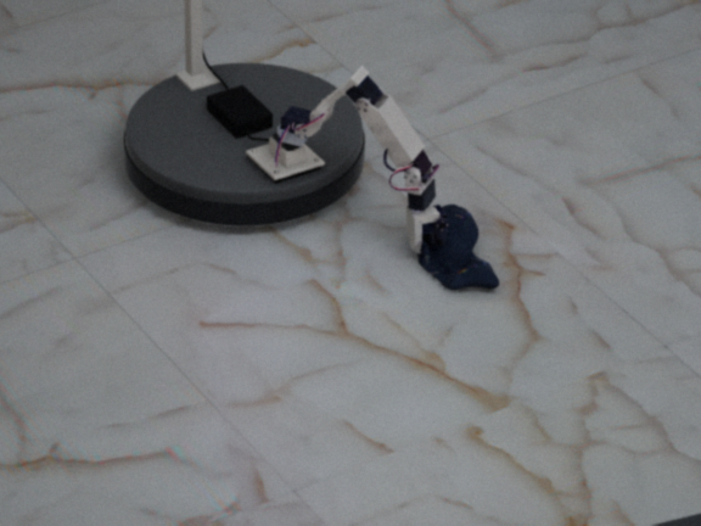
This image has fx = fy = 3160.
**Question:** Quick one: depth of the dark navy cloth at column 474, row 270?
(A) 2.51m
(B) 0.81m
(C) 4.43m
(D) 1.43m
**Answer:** C

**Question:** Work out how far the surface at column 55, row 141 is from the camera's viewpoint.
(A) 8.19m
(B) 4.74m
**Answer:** B

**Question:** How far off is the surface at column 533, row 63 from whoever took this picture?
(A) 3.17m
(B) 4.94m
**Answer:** B

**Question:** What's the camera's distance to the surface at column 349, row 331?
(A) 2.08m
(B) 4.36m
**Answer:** B

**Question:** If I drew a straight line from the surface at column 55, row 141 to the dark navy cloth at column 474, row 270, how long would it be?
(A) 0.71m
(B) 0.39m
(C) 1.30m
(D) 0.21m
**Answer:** A

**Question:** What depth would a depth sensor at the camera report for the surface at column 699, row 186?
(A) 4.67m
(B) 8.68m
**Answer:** A

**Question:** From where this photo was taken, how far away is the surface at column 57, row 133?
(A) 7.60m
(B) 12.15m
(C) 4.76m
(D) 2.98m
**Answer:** C

